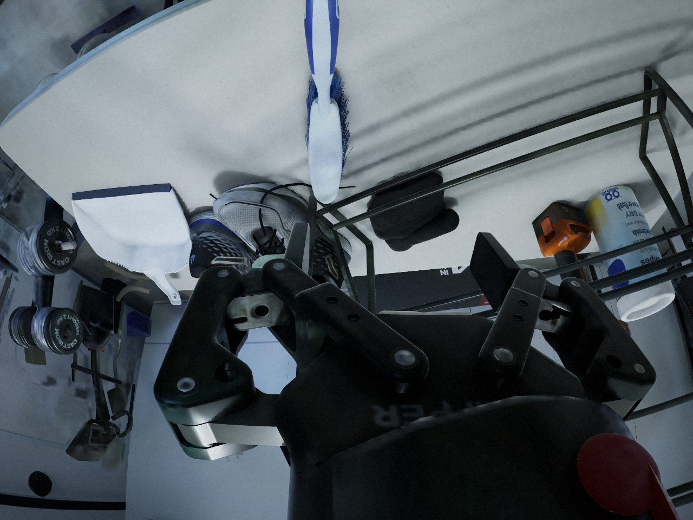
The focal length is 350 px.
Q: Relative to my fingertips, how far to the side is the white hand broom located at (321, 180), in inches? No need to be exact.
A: 2in left.
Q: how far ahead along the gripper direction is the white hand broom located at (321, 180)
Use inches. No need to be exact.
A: 9in.
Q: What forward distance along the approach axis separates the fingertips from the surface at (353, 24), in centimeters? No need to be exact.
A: 21cm.
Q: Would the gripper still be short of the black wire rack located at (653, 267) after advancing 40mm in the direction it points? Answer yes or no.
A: No.
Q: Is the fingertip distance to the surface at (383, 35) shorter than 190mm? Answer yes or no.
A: No.
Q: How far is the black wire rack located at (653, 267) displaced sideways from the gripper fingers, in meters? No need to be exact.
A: 0.24m right.
